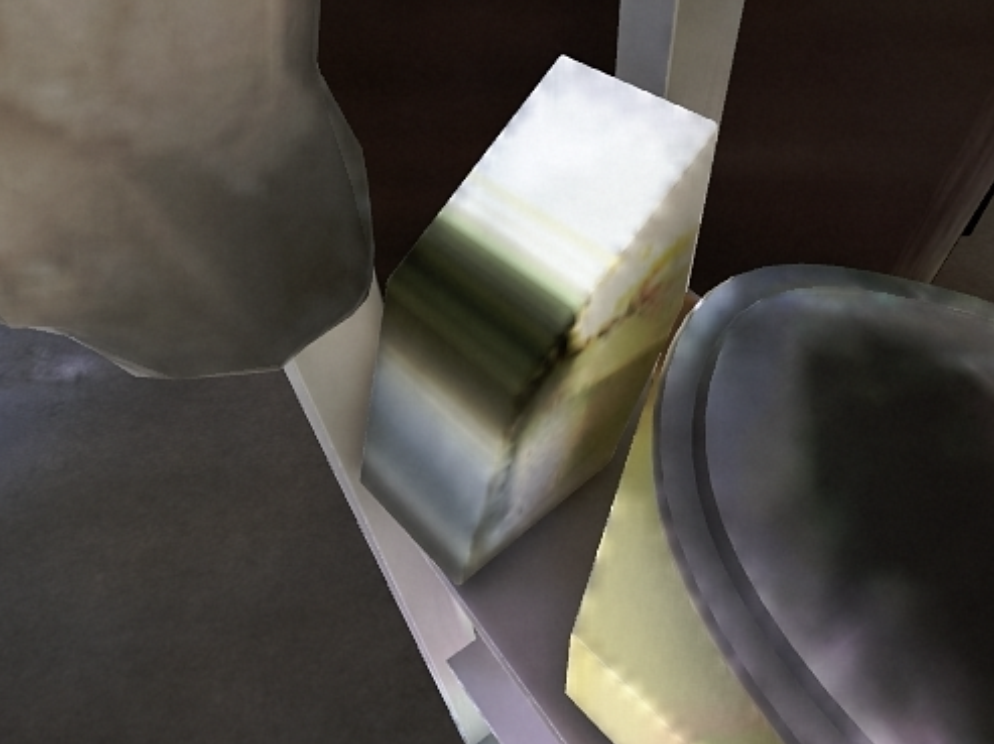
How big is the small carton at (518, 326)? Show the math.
Actual size ≈ 15.6 cm
Endpoints: (418, 543), (632, 84)
Size in the image = √((632 − 418)² + (543 − 84)²) = 506 px
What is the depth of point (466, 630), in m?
0.41
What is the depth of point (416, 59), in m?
0.34
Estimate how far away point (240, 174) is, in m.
0.08
